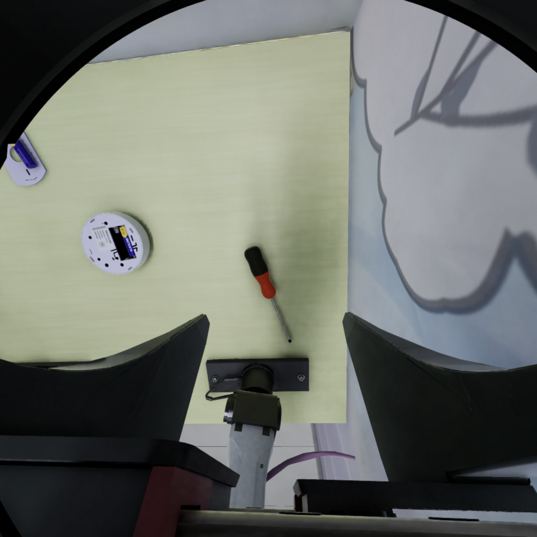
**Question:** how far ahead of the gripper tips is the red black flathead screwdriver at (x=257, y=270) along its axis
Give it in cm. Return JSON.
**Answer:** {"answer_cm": 19.4}

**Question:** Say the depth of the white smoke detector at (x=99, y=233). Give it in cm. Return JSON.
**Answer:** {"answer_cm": 38.2}

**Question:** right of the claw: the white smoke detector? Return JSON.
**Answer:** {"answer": false}

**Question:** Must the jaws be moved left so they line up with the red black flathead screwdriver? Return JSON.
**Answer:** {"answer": true}

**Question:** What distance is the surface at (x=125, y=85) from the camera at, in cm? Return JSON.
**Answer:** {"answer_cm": 35.1}

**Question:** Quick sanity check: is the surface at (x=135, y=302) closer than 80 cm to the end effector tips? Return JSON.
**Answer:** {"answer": true}

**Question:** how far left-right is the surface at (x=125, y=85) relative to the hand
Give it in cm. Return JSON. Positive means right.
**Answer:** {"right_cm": -22.6}

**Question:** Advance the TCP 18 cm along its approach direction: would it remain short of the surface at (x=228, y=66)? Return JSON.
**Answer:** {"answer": true}

